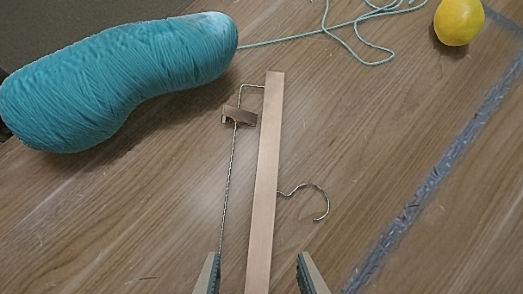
Estimate the distance from the camera to the blue yarn at (x=52, y=92). Roughly is fine.
27 centimeters
Tell me the distance from the viewpoint to the yellow lemon. Roughly is fine.
37 centimeters
How much distance lies between the wooden hanger bar at (x=256, y=276) and the yellow lemon at (x=463, y=27), point to point? Roughly is fine.
44 centimeters
What's your best estimate of how long the blue yarn at (x=52, y=92) is? Roughly is fine.
28 centimeters
